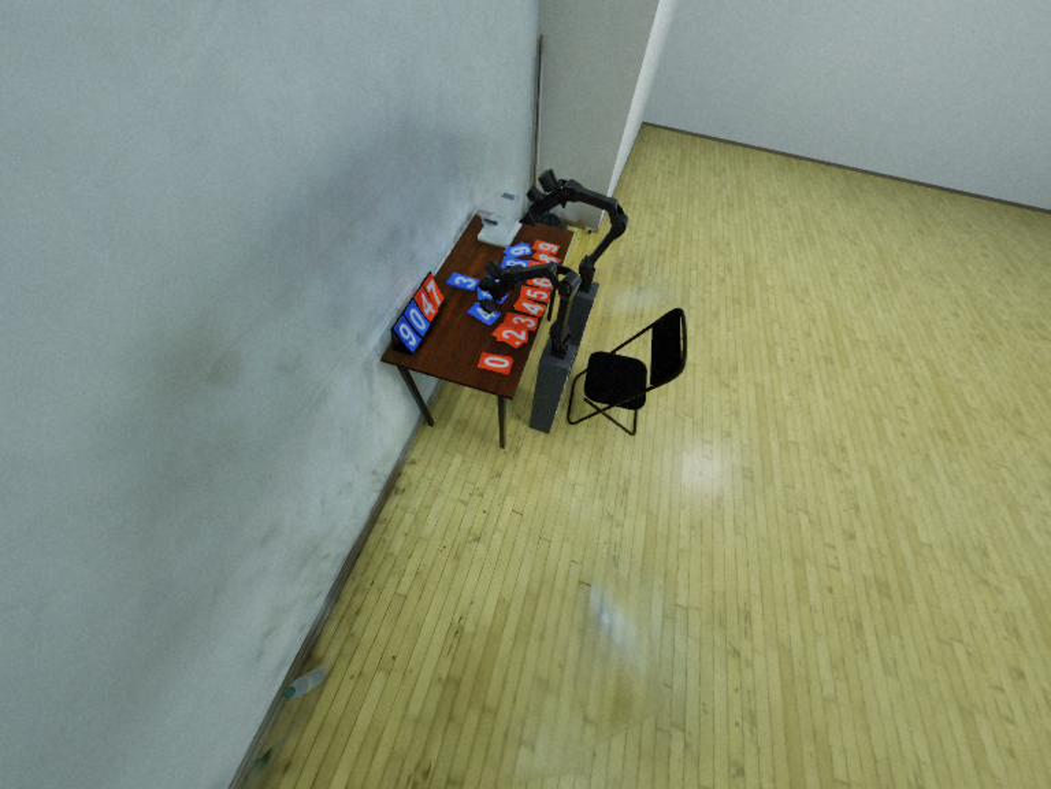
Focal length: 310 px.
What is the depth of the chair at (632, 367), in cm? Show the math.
Actual size ≈ 69.0 cm
Edges: (597, 414), (678, 308)
Size in pixels = √((678 - 597)² + (414 - 308)²) = 133 px
Distance from the camera = focal length · actual size / size in pixels = 310 · 69.0 / 133 = 160.8 cm
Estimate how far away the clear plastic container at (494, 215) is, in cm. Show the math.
Actual size ≈ 25.6 cm
Edges: (488, 234), (504, 190)
Size in pixels = √((504 - 488)² + (234 - 190)²) = 47 px
Distance from the camera = focal length · actual size / size in pixels = 310 · 25.6 / 47 = 168.9 cm
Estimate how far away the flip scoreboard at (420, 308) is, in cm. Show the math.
Actual size ≈ 37.1 cm
Edges: (395, 350), (437, 283)
Size in pixels = √((437 - 395)² + (350 - 283)²) = 79 px
Distance from the camera = focal length · actual size / size in pixels = 310 · 37.1 / 79 = 145.6 cm
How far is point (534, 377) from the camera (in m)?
2.221
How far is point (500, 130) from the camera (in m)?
1.970
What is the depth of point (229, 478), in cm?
85.6
